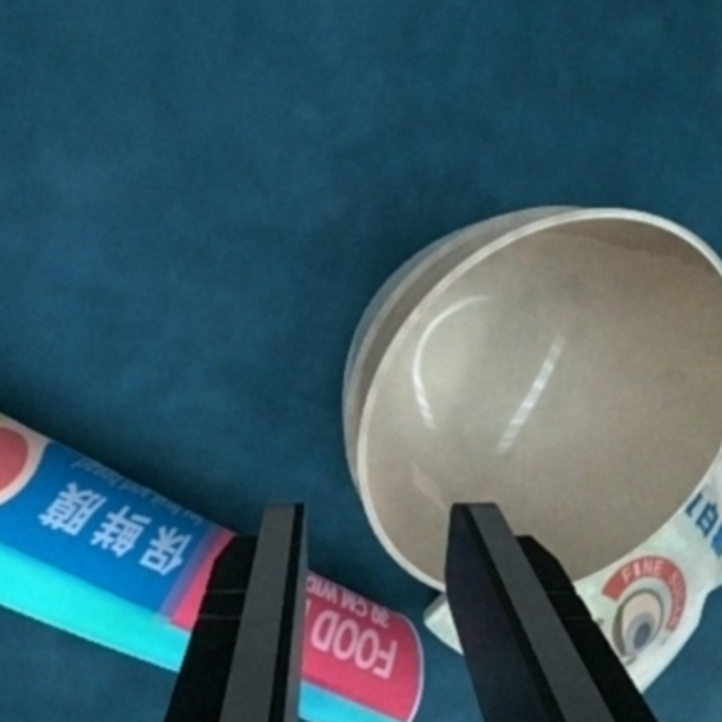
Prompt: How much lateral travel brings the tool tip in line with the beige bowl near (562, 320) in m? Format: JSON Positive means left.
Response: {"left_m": -0.080}

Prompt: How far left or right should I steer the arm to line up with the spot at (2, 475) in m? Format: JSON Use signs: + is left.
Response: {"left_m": 0.106}

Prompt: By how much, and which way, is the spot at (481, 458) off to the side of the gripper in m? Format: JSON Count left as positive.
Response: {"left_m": -0.052}

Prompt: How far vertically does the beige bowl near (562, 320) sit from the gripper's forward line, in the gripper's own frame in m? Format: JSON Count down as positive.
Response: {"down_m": -0.010}

